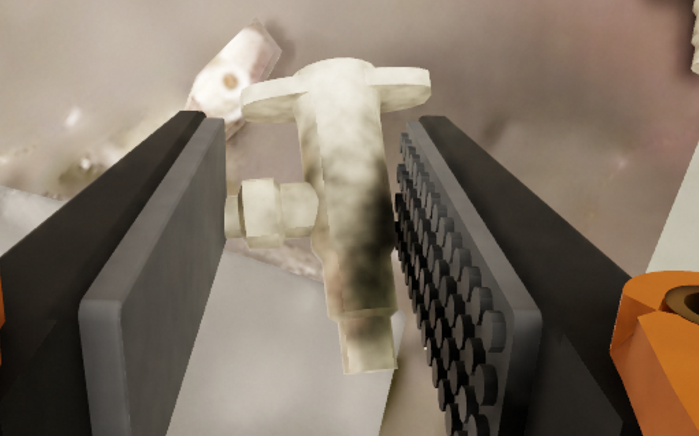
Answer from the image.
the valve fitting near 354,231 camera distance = 10.4 cm
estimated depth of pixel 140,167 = 7.6 cm
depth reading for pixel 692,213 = 106.4 cm
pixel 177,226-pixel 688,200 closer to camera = pixel 177,226
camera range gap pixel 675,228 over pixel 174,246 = 99.0 cm
